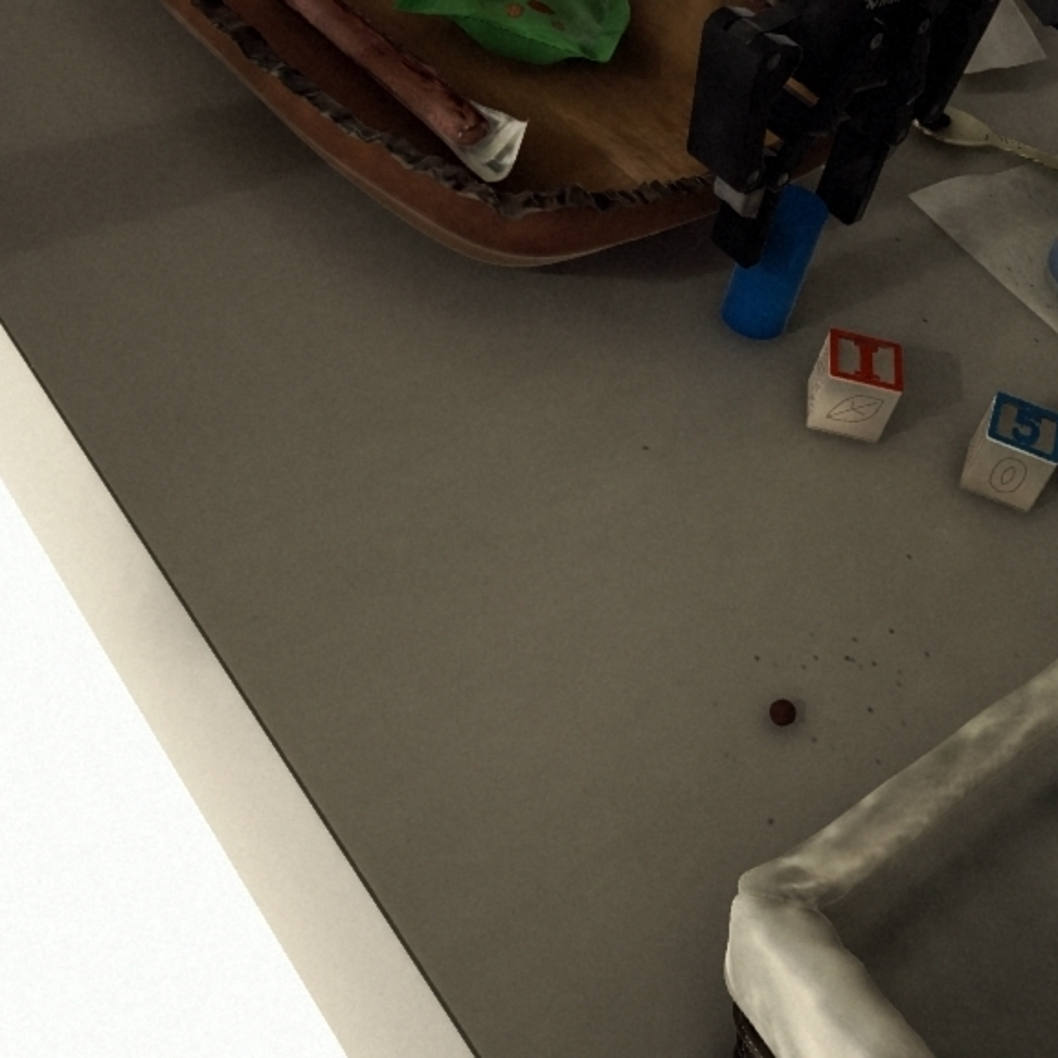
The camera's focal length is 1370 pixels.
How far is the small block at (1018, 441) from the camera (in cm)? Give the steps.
True size ≈ 4.1 cm
Edge pixels: (995, 501), (1033, 404)
Size in pixels = sqrt((1033 - 995)^2 + (501 - 404)^2) = 104 px
Distance = focal length * true size / size in pixels = 1370 * 4.1 / 104 = 54.0 cm
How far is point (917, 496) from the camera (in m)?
0.54
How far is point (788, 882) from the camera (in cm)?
30.8
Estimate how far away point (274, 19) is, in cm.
63.4
